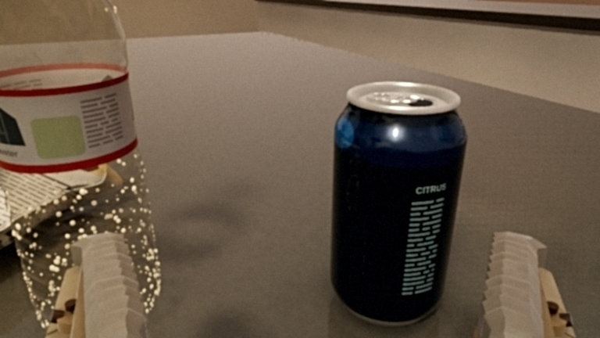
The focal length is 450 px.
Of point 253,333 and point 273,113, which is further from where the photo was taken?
point 273,113

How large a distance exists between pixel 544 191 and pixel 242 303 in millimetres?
295

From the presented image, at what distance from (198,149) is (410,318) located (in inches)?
13.12

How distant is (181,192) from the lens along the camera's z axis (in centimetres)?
40.0

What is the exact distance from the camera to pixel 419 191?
0.674ft

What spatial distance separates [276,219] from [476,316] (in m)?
0.162

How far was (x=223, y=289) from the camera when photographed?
275mm

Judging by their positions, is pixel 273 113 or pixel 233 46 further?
pixel 233 46

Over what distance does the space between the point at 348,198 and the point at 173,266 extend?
141 mm

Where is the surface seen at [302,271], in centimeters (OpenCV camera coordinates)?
(0.2, 6.7, 29.1)

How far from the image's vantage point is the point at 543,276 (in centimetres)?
13.9

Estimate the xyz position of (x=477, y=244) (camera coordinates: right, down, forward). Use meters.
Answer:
(0.127, 0.054, 0.322)

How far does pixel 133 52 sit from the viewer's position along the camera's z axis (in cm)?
119.2

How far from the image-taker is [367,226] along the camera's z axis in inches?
8.58

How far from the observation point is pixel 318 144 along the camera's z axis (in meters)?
0.520

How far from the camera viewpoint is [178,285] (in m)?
0.278

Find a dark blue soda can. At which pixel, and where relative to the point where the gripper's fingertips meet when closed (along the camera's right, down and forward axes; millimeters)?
[413,123], offset (47, -50, 27)

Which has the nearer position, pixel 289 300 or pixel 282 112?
pixel 289 300
